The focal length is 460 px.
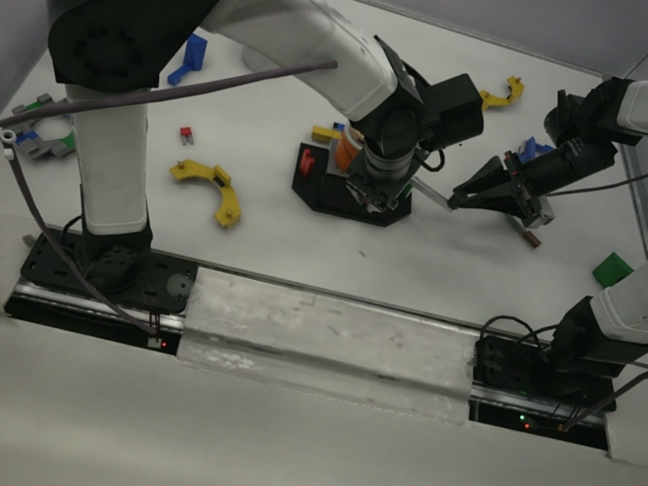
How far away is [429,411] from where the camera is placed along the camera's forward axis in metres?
0.618

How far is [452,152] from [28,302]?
29.09 inches

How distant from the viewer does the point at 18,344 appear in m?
0.540

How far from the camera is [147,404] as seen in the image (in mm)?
539

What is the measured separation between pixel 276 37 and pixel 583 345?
0.494m

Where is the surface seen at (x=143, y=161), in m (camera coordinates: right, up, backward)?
(-0.156, 0.071, -0.401)

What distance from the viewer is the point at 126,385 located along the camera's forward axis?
0.544m

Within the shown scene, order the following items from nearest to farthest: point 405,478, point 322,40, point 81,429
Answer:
point 322,40, point 81,429, point 405,478

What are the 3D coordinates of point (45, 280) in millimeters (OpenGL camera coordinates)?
(-338, -46, -560)

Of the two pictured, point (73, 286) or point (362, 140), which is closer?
point (73, 286)

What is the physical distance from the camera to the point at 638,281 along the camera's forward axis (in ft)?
1.647

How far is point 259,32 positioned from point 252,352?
16.19 inches

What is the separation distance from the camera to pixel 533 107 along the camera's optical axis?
38.72 inches

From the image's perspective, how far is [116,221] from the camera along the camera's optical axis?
1.463 ft

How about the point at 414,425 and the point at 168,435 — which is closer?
the point at 168,435

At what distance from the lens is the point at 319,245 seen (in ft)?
2.305

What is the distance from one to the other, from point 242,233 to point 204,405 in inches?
9.75
